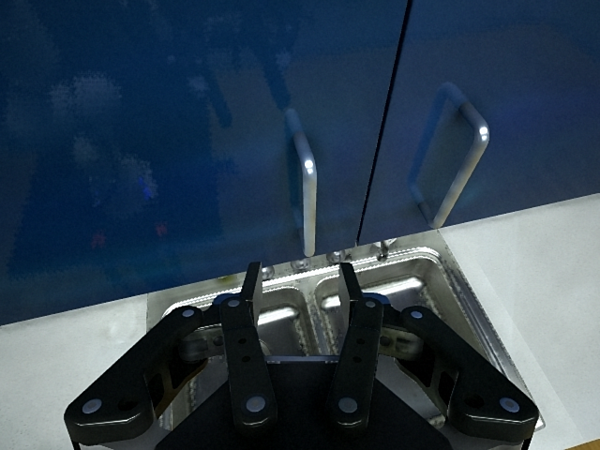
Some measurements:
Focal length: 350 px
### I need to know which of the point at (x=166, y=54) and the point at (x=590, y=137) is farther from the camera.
The point at (x=590, y=137)

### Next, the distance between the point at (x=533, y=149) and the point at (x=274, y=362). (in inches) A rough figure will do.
Approx. 11 inches

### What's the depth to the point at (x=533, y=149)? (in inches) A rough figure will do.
Approx. 11 inches

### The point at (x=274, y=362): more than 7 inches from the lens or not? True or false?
False

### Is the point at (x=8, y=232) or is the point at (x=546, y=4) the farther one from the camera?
The point at (x=8, y=232)

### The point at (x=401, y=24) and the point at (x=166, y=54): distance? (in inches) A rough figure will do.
Approx. 4 inches

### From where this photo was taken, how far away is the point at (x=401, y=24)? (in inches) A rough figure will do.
Approx. 7 inches

